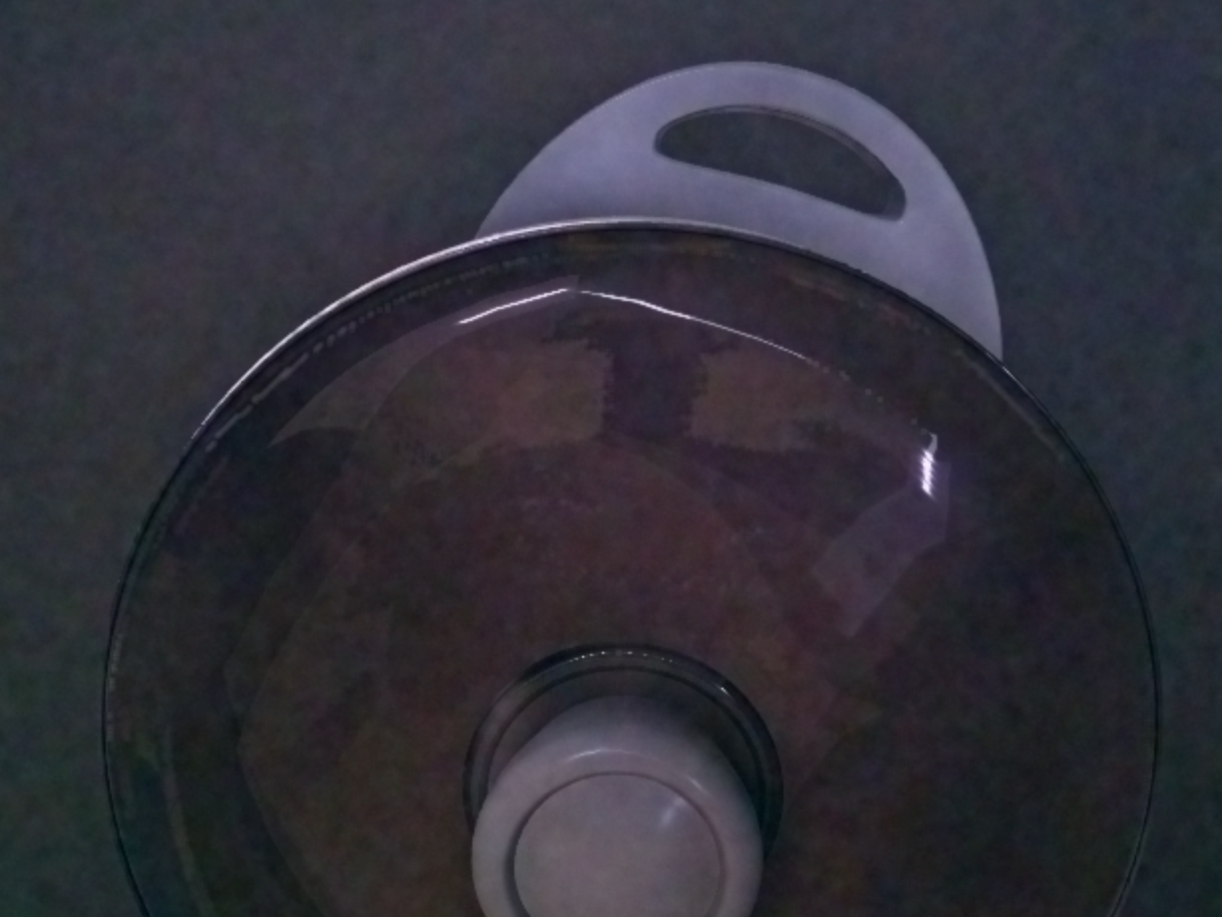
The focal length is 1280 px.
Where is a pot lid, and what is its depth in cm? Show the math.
Location: (509, 740)
Edges: (97, 715), (1161, 715)
Span in pixels = 1161 - 97 = 1064 px
True span ~ 11.2 cm
Depth = focal length * true span / span in pixels = 1280 * 11.2 / 1064 = 13.5 cm
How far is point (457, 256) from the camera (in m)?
0.127
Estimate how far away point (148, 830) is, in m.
0.137
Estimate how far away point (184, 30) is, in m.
0.180
